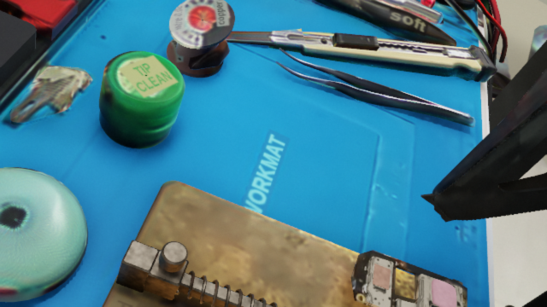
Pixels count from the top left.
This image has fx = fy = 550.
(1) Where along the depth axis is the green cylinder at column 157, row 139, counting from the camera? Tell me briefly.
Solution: 21 centimetres, roughly.
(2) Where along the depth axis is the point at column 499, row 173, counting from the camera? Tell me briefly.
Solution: 17 centimetres, roughly.
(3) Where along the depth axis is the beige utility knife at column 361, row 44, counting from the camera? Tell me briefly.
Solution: 30 centimetres, roughly.
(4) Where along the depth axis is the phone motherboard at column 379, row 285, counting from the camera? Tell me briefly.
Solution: 19 centimetres, roughly.
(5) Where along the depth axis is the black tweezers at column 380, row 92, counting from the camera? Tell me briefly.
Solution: 28 centimetres, roughly.
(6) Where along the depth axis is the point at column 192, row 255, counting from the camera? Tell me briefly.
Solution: 18 centimetres, roughly.
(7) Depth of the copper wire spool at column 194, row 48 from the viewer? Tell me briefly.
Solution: Looks like 23 centimetres.
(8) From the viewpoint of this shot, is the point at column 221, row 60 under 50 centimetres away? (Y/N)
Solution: Y.
